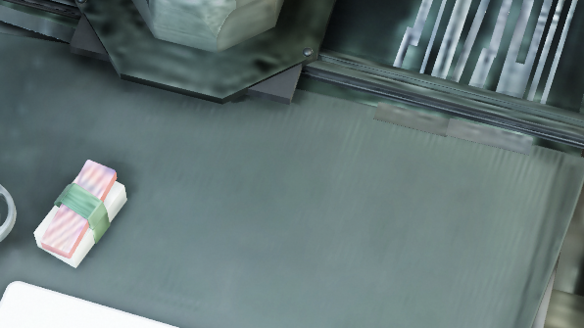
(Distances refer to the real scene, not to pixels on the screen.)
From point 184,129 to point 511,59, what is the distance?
10.67 inches

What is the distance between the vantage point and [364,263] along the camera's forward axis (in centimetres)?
130.8

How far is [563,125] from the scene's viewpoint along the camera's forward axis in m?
1.345

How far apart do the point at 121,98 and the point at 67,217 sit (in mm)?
136

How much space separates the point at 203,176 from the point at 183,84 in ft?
0.244

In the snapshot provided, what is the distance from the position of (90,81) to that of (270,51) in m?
0.149

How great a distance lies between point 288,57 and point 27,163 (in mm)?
222

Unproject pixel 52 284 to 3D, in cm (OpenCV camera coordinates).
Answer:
(-18.1, 9.1, 130.1)

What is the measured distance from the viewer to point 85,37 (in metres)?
1.380

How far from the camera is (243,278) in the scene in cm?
130.2

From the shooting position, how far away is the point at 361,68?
1.378 metres

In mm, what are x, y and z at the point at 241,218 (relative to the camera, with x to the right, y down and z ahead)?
(-39, 42, 1327)

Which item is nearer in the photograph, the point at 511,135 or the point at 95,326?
the point at 95,326

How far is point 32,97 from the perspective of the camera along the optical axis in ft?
4.534

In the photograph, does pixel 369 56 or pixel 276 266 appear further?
pixel 369 56

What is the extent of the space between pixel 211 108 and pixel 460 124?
0.652ft

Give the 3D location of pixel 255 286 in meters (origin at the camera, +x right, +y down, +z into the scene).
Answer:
(-0.028, 0.092, 1.299)

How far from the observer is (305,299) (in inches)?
50.93

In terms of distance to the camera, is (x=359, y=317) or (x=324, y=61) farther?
(x=324, y=61)

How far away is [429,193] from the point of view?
1337 millimetres

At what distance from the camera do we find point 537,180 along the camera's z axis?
4.404 feet
